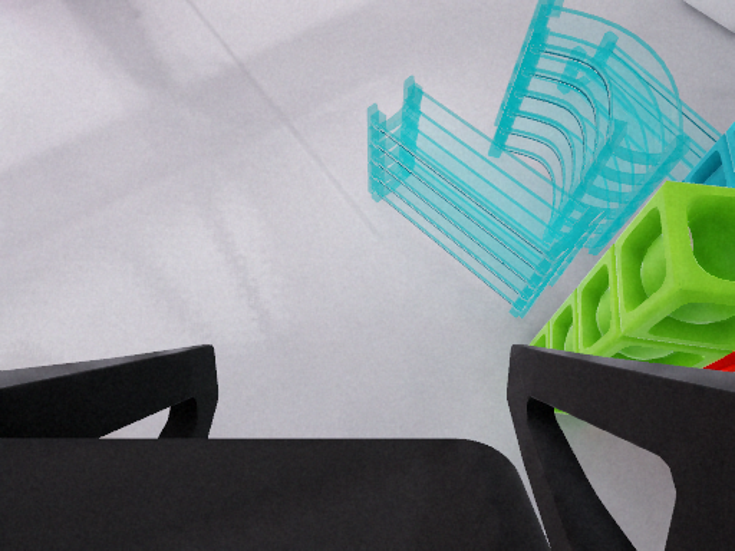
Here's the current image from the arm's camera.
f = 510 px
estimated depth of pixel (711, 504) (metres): 0.054
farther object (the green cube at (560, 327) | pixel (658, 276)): green cube at (560, 327)
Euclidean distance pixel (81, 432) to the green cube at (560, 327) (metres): 0.266
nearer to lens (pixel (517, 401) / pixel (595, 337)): pixel (517, 401)
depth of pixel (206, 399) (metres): 0.113
